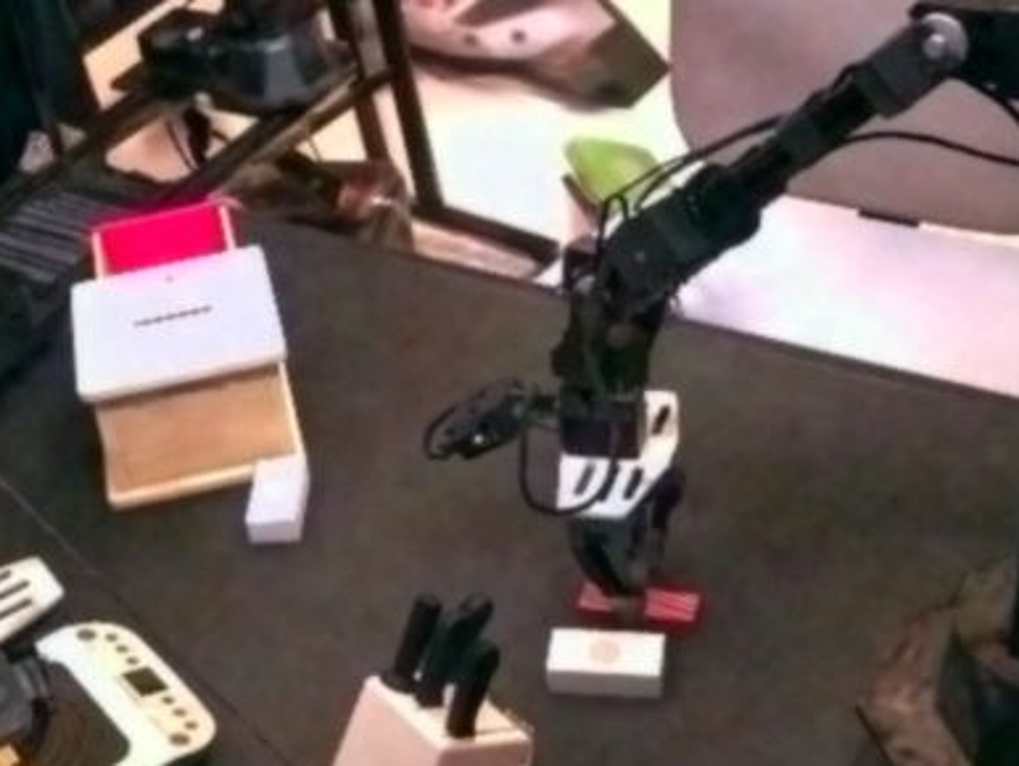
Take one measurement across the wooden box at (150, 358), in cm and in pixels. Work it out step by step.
Real span ≈ 15.1 cm
Opposite edges: (76, 375), (281, 330)
Span in pixels = sqrt((281 - 76)^2 + (375 - 330)^2) = 210 px
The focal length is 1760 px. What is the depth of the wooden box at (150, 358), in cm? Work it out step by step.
Distance from the camera = focal length * real span / span in pixels = 1760 * 15.1 / 210 = 126.6 cm
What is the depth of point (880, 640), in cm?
110.4
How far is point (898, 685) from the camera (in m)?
1.026
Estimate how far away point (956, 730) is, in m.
0.982
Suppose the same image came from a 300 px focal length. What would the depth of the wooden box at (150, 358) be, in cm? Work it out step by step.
Distance from the camera = focal length * real span / span in pixels = 300 * 15.1 / 210 = 21.6 cm
